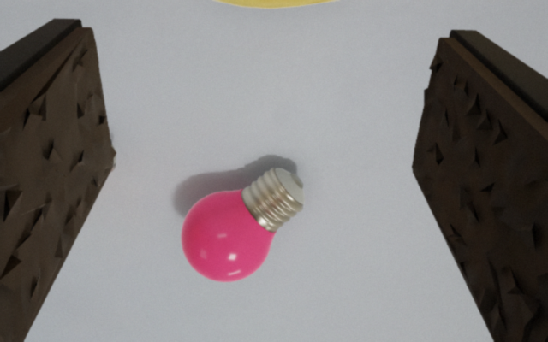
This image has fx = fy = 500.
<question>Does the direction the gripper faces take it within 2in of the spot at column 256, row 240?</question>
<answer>no</answer>
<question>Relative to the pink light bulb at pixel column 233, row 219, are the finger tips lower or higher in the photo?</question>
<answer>In the photo, the finger tips appear higher than the pink light bulb at pixel column 233, row 219.</answer>
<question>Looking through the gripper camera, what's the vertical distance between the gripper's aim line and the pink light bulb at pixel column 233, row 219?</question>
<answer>Offset is 3.9in down.</answer>
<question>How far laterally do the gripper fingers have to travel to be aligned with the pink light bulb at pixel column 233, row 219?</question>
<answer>Best guess: 0.6in left.</answer>
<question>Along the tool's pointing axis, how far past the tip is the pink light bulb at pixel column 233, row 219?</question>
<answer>Estimated 3.9in.</answer>
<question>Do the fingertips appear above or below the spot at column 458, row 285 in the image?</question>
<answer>The fingertips appear above the spot at column 458, row 285 in the image.</answer>
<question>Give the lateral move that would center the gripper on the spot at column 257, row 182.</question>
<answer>Should be 0.2in left.</answer>
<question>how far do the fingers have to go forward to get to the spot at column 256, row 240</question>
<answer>Around 3.8in forward.</answer>
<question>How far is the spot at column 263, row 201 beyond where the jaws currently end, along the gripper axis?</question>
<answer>Something like 4.1in.</answer>
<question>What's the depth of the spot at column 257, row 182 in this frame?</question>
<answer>I'd estimate 9.0in.</answer>
